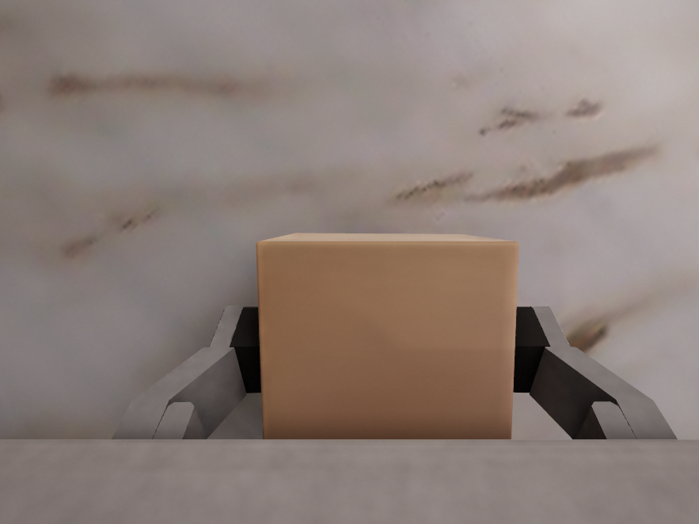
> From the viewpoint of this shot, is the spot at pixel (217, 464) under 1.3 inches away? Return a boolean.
false
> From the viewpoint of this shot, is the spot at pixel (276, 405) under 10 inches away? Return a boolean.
true
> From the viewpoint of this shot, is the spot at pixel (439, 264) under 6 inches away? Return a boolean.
true
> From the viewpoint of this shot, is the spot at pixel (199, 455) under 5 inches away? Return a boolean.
true
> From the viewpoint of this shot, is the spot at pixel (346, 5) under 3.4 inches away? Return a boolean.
false
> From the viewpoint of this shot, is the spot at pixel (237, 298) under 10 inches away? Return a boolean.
true
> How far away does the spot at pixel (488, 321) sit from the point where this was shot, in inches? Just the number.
3.9
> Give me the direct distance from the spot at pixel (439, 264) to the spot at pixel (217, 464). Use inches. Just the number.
2.3
